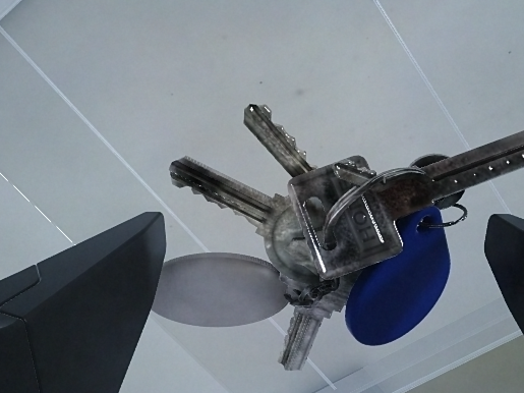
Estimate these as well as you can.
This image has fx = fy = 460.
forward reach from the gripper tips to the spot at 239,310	0.6 cm.
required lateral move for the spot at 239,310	Left.
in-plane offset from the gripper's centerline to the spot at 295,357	0.6 cm left, 4.5 cm down.
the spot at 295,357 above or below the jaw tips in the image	Below.
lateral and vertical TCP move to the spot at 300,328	0.5 cm left, 3.2 cm down.
